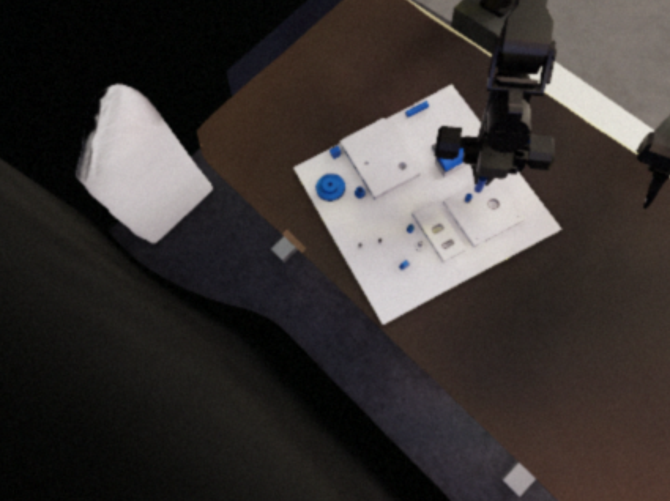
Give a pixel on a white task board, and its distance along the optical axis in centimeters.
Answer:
(435, 259), 92.9 centimeters

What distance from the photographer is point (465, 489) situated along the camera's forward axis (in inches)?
60.92

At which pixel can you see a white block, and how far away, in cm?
(133, 136), 154.3 cm

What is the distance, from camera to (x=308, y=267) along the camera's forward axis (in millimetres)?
1845

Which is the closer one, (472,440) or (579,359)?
(579,359)

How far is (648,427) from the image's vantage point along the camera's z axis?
80.8 centimetres

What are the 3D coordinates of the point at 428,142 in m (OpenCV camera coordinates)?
(0.190, -0.223, 1.011)

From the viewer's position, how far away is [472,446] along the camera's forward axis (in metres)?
1.587

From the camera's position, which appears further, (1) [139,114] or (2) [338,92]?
(1) [139,114]

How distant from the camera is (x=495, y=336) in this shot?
87.8 centimetres

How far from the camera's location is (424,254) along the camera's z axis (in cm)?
93.4

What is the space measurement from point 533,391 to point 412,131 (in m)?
0.559

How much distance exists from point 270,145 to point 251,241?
89.2 cm

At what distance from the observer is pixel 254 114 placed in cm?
108.5

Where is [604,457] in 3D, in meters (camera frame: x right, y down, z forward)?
(0.442, 0.342, 0.799)

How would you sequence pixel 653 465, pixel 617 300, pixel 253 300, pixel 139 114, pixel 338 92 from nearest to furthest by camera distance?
pixel 653 465 < pixel 617 300 < pixel 338 92 < pixel 139 114 < pixel 253 300

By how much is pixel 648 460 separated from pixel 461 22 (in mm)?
963

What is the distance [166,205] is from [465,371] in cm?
137.9

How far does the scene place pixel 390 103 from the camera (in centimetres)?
105.8
